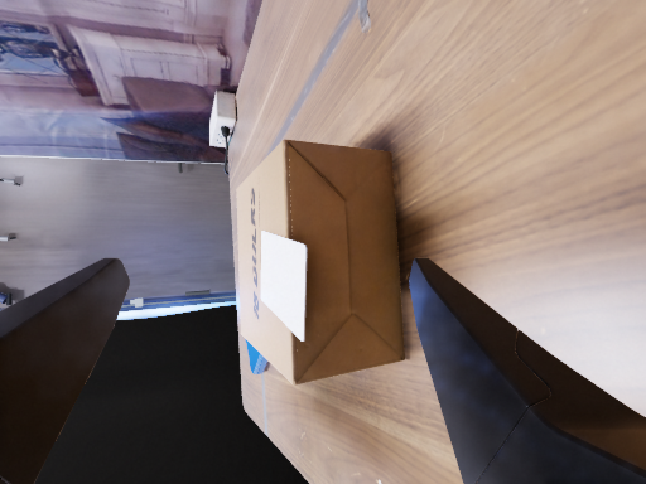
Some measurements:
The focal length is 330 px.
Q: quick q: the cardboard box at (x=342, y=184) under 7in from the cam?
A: no
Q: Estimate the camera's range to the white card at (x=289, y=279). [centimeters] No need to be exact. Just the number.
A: 19
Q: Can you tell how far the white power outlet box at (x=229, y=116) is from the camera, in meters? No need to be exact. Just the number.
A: 0.75
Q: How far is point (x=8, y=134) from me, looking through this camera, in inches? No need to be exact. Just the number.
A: 32
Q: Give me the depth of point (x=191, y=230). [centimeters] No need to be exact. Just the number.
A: 193
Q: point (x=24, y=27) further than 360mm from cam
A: yes
